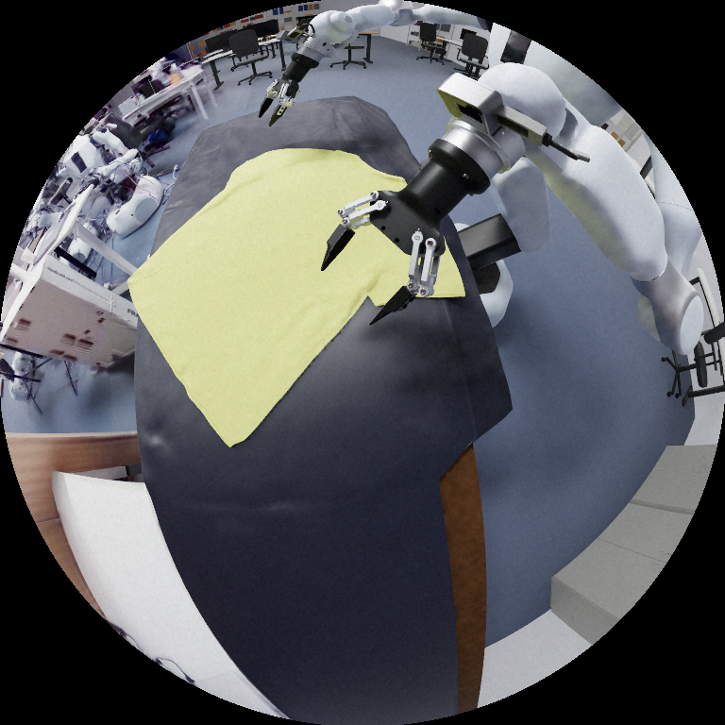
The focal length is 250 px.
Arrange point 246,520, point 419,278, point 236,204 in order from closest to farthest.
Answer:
point 419,278 → point 246,520 → point 236,204

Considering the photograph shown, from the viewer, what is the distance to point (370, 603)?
284mm

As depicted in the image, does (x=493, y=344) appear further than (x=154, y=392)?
Yes

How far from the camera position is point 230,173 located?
0.449 metres

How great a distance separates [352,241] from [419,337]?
0.671 feet

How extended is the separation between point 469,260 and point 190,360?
2.865 ft

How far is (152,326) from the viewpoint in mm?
361

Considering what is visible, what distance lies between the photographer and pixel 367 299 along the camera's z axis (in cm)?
38.5

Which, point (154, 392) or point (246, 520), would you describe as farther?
point (154, 392)

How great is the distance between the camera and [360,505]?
1.061ft

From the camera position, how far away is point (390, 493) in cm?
32.9

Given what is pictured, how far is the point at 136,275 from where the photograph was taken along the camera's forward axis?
0.381 meters

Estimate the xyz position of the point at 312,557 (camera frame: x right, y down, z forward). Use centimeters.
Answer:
(-7.7, 30.1, 30.2)

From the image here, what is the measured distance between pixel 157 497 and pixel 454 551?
537 millimetres

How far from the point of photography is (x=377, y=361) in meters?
0.366

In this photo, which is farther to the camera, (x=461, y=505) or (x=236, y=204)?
(x=236, y=204)

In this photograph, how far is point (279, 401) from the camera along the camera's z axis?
1.145 feet

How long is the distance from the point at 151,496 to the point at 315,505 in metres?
0.324

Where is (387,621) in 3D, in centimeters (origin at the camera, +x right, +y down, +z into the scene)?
(4.5, 46.1, 27.4)

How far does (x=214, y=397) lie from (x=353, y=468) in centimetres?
23.8

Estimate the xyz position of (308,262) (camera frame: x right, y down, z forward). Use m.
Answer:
(-0.091, -0.167, 0.392)

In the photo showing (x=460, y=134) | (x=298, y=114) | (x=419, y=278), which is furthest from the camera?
(x=298, y=114)

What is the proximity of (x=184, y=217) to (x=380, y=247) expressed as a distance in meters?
0.474
